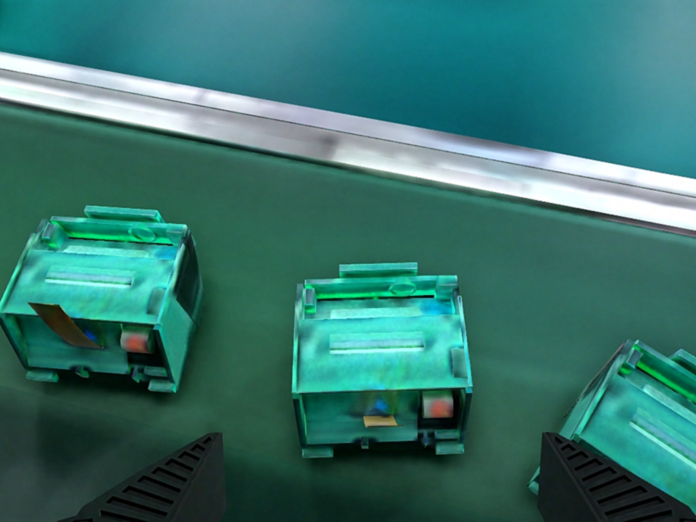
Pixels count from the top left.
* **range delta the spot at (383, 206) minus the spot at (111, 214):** 5 cm
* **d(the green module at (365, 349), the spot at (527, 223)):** 14 cm
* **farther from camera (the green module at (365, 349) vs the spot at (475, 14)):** The spot at (475, 14)
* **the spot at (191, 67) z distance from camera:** 36 cm
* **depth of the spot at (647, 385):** 22 cm
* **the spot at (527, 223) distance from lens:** 30 cm
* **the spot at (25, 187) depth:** 33 cm
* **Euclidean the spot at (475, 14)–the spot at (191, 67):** 20 cm
